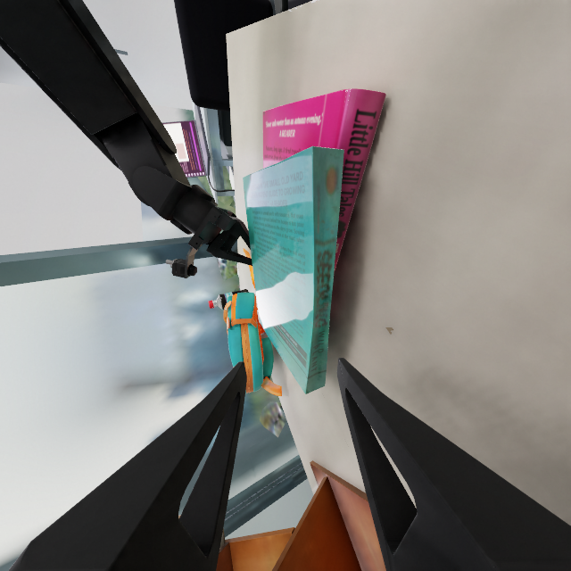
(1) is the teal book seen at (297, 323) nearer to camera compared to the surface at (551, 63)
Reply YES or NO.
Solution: NO
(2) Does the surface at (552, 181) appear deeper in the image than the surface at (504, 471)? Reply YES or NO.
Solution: NO
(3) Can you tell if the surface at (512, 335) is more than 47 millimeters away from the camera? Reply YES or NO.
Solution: YES
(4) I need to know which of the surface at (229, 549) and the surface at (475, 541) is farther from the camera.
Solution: surface at (229, 549)
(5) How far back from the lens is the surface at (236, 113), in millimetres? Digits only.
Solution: 406
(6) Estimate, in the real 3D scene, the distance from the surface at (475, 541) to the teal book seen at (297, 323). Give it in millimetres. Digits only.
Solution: 172
